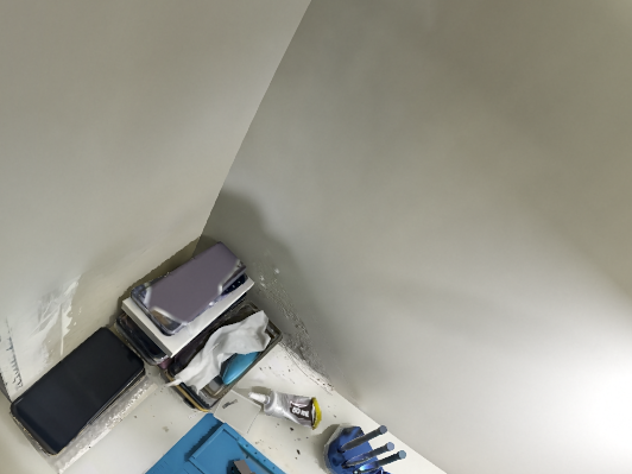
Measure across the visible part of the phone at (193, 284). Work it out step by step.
True size ≈ 5.9 cm
Edge pixels: (177, 267), (210, 303)
Size in pixels = √((210 − 177)² + (303 − 267)²) = 49 px
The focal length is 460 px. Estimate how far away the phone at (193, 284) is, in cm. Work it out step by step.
Distance from the camera = focal length × true size ÷ size in pixels = 460 × 5.9 ÷ 49 = 55.4 cm
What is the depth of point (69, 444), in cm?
40.8
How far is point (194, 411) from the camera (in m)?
0.515
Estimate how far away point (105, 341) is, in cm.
49.6
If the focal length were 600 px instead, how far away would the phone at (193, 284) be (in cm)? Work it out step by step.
Distance from the camera = focal length × true size ÷ size in pixels = 600 × 5.9 ÷ 49 = 72.2 cm
